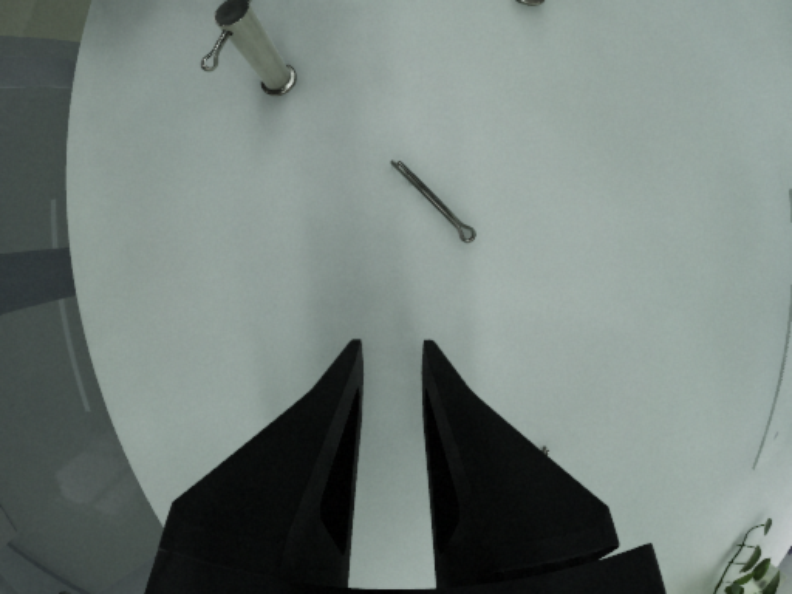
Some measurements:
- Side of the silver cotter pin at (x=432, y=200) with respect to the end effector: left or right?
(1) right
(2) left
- (1) right
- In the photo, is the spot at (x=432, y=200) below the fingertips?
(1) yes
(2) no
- (2) no
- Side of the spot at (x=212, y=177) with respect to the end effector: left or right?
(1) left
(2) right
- (1) left
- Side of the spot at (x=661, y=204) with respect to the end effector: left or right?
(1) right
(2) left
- (1) right
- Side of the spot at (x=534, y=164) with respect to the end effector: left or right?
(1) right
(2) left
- (1) right
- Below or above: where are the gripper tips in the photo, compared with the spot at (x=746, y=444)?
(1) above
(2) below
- (1) above
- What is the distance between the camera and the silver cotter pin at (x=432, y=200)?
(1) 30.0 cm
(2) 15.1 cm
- (2) 15.1 cm
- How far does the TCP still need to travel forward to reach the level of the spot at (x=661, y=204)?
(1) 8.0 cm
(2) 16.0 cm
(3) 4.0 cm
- (1) 8.0 cm
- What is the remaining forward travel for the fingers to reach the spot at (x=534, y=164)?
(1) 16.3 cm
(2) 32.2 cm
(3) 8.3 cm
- (3) 8.3 cm
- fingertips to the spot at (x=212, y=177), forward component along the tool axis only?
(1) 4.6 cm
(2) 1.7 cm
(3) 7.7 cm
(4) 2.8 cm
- (3) 7.7 cm
